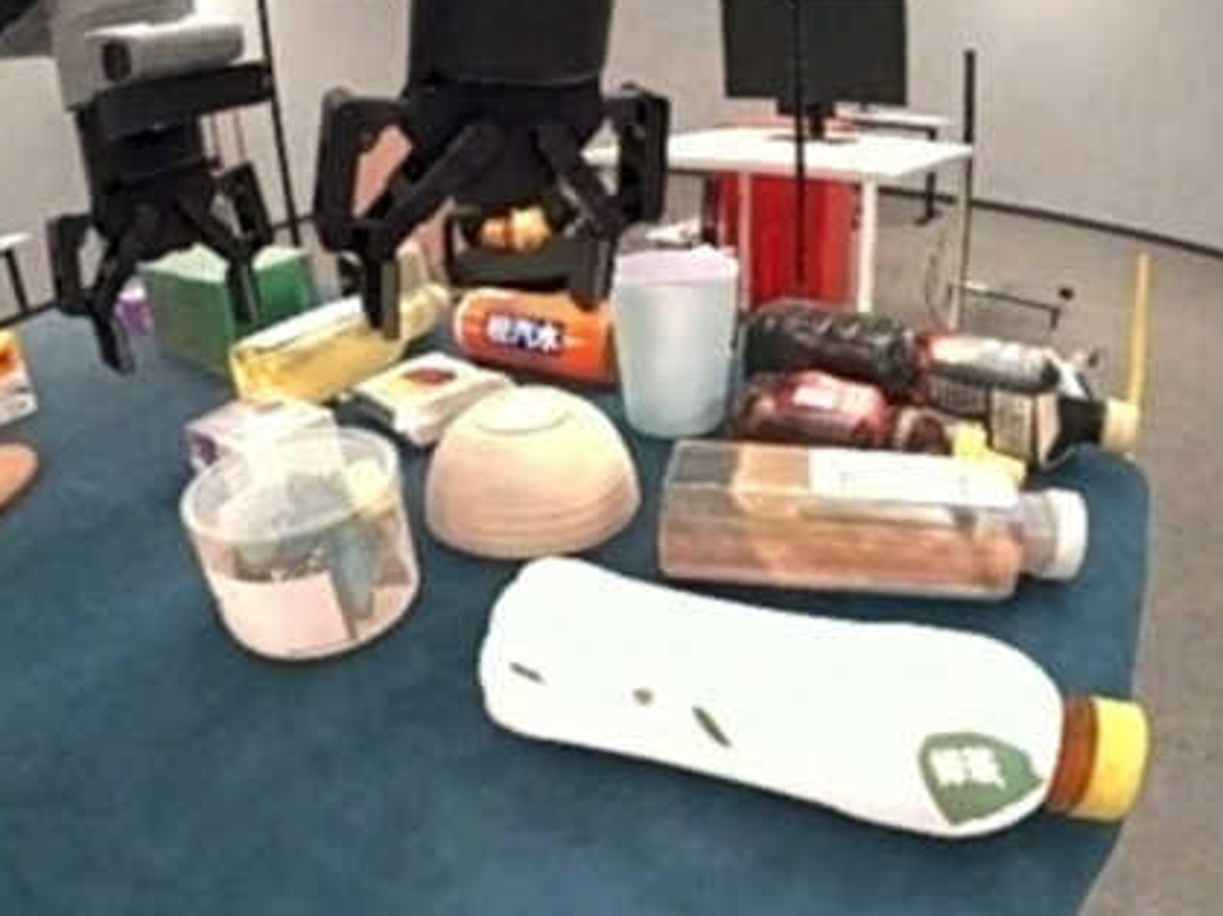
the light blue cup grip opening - 0.07 m.
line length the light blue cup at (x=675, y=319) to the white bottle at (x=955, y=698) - 0.29 m.
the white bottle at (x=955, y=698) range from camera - 0.20 m.
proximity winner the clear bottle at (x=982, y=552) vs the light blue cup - The clear bottle.
